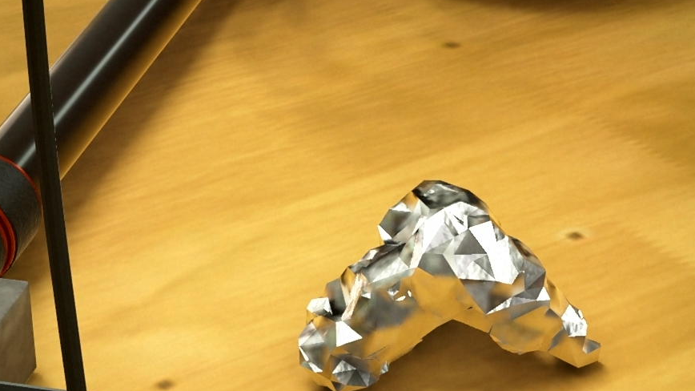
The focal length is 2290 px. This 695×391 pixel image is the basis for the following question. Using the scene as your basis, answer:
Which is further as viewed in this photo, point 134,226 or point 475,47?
point 475,47

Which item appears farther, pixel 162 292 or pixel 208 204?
pixel 208 204

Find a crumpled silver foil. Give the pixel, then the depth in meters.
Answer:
[410,282], 0.660 meters

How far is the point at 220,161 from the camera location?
0.82 meters

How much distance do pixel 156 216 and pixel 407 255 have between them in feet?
0.48

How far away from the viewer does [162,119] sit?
0.85 metres

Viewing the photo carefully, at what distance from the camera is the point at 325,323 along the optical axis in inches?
26.40

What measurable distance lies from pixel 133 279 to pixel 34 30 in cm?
31.8

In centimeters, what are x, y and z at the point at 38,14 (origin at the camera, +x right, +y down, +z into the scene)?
(-5.8, -3.4, 43.0)

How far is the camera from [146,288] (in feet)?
2.42

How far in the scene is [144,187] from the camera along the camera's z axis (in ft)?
2.63

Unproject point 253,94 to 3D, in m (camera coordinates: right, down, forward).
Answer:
(-0.036, -0.038, 0.868)

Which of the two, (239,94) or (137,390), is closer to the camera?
(137,390)

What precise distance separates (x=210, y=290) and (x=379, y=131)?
0.13 m

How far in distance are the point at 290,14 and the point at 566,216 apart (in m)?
0.20

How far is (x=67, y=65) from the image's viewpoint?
80.2 cm

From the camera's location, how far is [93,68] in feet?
2.64

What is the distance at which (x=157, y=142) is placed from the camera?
83.3cm
